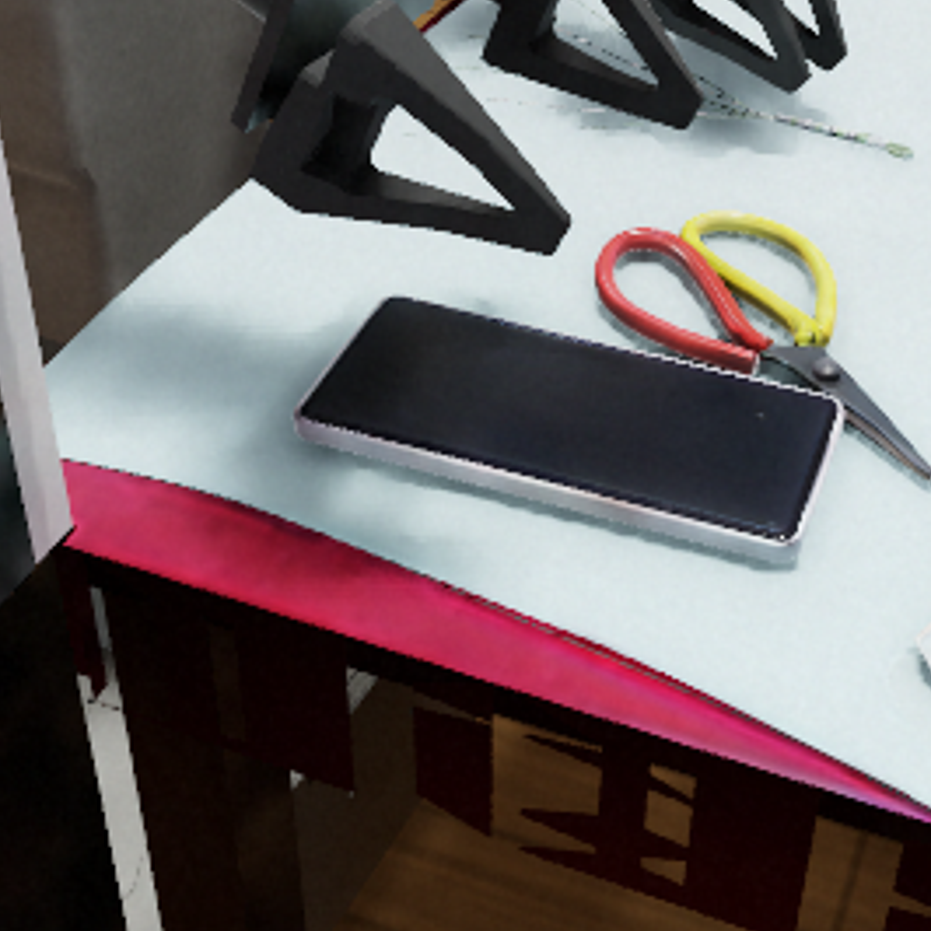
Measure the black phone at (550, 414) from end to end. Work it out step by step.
Actual span ~ 16.6 cm
Edge pixels: (333, 358), (821, 484)
Apparent span = sqrt((821 - 333)**2 + (484 - 358)**2) = 504 px
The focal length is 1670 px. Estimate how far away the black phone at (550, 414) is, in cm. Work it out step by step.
Depth = focal length * actual span / apparent span = 1670 * 16.6 / 504 = 55.0 cm
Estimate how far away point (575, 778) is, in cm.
135.4
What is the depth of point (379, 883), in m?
1.264
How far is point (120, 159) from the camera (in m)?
0.879
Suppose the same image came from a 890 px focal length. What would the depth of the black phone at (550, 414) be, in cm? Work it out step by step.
Depth = focal length * actual span / apparent span = 890 * 16.6 / 504 = 29.3 cm
